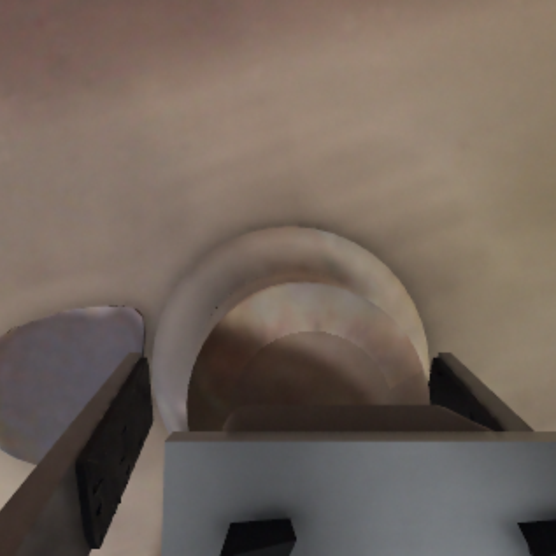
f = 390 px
The range from the camera to pixel (4,153) is 0.18 metres.
Measured from the camera, pixel (491,365) is 0.18 metres away.
Relative to where the gripper currently aims, pixel (4,153) lies 0.13 metres left and 0.07 metres up.
